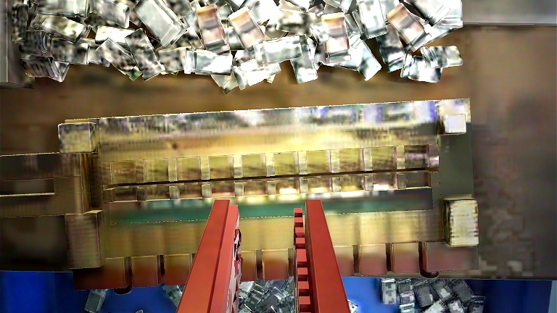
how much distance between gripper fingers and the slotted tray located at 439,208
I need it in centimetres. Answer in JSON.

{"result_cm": 7.5}

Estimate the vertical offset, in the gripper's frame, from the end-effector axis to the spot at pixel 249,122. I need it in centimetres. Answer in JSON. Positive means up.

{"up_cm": 1.0}

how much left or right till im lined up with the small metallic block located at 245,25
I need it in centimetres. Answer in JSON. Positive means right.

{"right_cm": -0.9}

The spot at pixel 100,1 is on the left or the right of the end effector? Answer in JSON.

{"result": "left"}

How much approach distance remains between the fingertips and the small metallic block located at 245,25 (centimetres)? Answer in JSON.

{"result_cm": 6.9}

